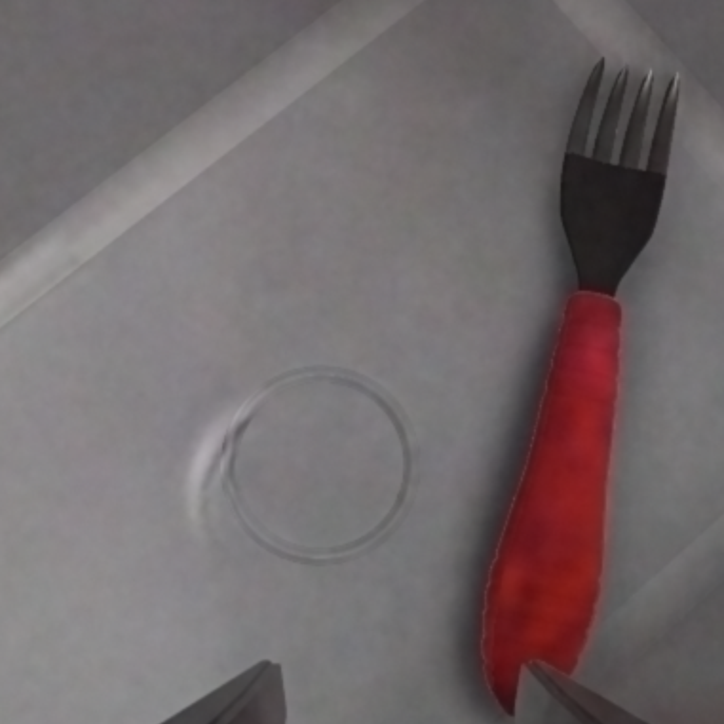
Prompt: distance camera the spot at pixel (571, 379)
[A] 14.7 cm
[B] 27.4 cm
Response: [A] 14.7 cm

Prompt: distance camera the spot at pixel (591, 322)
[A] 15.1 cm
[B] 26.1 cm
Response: [A] 15.1 cm

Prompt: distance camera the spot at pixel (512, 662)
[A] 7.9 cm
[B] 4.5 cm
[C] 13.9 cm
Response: [C] 13.9 cm

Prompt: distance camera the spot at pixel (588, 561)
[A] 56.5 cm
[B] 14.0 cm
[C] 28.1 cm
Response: [B] 14.0 cm

